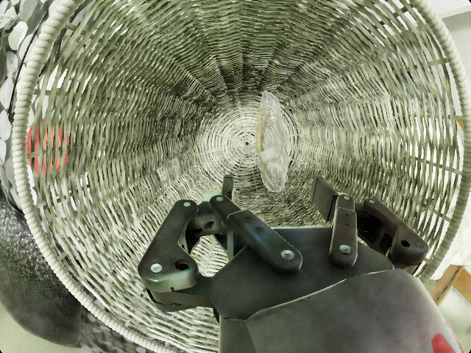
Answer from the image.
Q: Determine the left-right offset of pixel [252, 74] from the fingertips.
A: 10 millimeters to the left
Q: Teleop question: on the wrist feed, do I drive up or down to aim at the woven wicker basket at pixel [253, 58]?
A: Up
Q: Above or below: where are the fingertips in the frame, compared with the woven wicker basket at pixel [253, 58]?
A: Below
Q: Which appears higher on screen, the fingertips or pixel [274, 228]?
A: The fingertips
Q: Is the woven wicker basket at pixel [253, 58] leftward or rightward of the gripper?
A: Left
